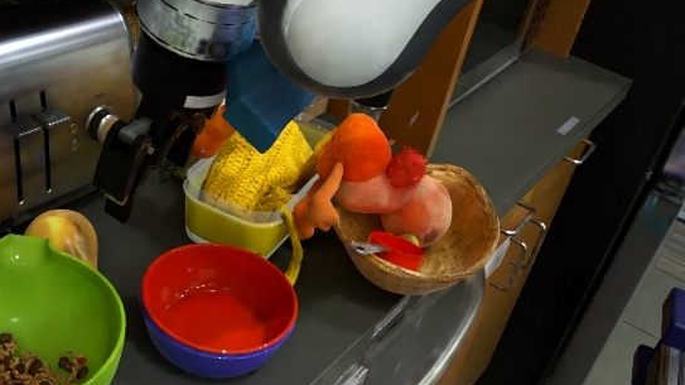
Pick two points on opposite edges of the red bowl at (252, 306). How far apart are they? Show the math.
True size: about 14.0 cm
Edge pixels: (141, 299), (296, 299)
Apparent size = 296 - 141 = 155 px
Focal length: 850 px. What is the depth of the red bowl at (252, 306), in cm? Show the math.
Distance = focal length * true size / apparent size = 850 * 14.0 / 155 = 76.8 cm
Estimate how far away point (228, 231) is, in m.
0.864
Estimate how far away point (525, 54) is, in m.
1.555
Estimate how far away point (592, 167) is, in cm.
166.3
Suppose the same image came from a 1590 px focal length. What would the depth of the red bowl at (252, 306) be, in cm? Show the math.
Distance = focal length * true size / apparent size = 1590 * 14.0 / 155 = 143.6 cm
